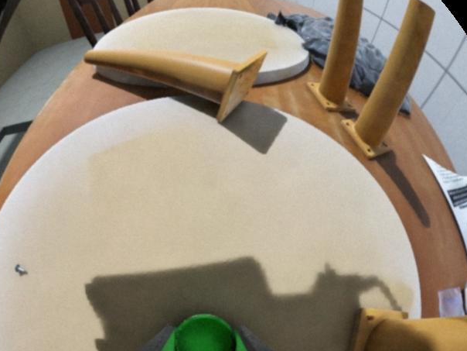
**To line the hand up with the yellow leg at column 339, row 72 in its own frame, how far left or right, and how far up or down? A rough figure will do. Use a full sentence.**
The gripper should go 16 cm to the right and 16 cm up.

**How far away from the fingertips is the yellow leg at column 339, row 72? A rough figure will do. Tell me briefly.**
29 cm, roughly.

